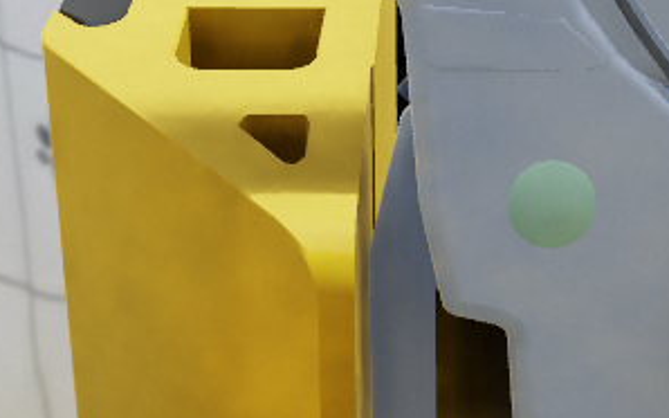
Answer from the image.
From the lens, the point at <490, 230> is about 7.0 centimetres away.
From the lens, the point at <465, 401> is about 7.5 centimetres away.
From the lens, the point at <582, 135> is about 6.9 centimetres away.
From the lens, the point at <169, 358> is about 8.3 centimetres away.
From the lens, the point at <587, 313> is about 7.1 centimetres away.
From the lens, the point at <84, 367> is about 9.4 centimetres away.
